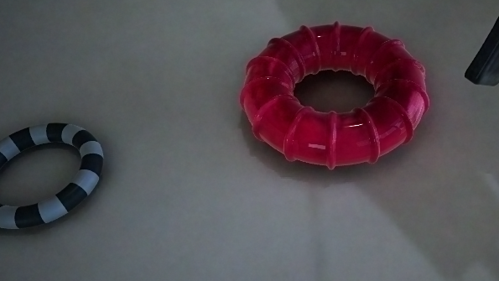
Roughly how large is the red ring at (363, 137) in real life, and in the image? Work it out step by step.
Real size ~ 9.1 cm
Edges: (242, 107), (425, 82)
Apparent size = sqrt((425 - 242)**2 + (107 - 82)**2) = 185 px
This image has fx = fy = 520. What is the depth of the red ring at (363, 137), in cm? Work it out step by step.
Distance = focal length * real size / apparent size = 520 * 9.1 / 185 = 25.6 cm
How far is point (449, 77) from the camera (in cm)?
29.2
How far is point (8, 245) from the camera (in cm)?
22.7
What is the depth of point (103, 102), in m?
0.285
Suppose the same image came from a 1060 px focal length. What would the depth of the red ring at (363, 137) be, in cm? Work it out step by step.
Distance = focal length * real size / apparent size = 1060 * 9.1 / 185 = 52.1 cm
